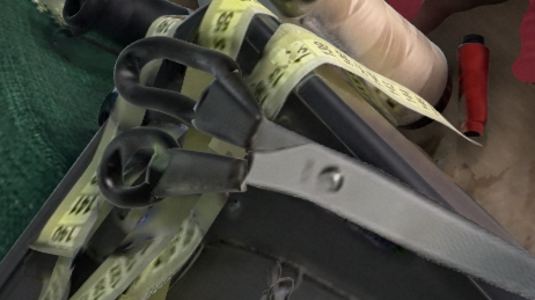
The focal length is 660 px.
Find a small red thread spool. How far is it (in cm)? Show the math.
Position in the image: (468, 110)
Edge pixels: (473, 33), (473, 137)
Size in pixels = 137 - 33 = 104 px
Physical size ≈ 5.3 cm
Distance = focal length * physical size / size in pixels = 660 * 5.3 / 104 = 33.6 cm
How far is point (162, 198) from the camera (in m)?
0.223
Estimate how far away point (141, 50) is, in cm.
25.5
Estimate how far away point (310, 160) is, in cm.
18.2
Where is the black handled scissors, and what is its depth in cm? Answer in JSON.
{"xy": [349, 182], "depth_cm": 17.1}
